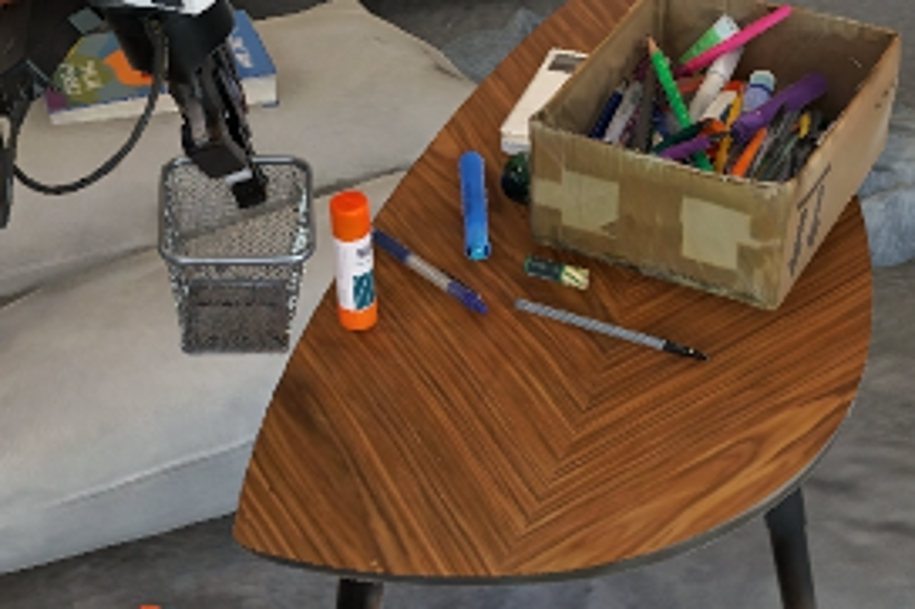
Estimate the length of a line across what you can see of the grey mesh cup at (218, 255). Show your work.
True span ≈ 9.6 cm
Edge pixels: (158, 255), (312, 255)
Span in the image = 312 − 158 = 154 px
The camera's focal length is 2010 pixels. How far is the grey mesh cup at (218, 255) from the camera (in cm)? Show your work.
Distance from the camera = focal length × true span / span in the image = 2010 × 9.6 / 154 = 125.3 cm
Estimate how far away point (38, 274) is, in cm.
196.0
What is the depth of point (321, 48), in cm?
220.4
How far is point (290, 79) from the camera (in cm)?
214.4
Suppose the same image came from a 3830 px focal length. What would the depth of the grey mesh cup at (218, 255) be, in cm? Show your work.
Distance from the camera = focal length × true span / span in the image = 3830 × 9.6 / 154 = 238.8 cm
